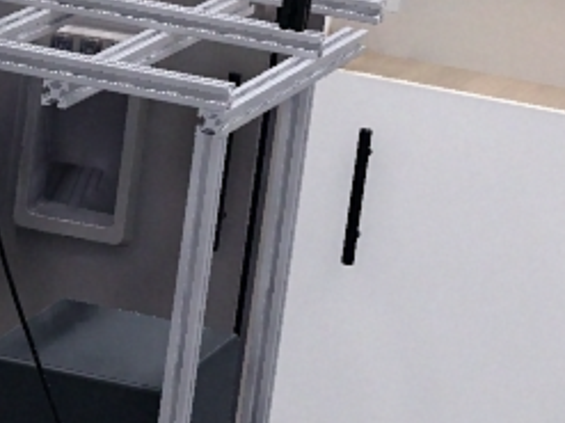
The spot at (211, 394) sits 3.28 m from the camera.
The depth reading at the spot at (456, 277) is 3.77 m.
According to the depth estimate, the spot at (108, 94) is 3.83 m from the camera.
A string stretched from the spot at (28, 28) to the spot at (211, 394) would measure 0.34 m.
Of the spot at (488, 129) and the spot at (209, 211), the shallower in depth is the spot at (209, 211).
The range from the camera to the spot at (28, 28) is 3.32 m.
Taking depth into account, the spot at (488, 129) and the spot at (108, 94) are 0.37 m apart.
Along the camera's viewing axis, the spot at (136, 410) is 3.15 m out.
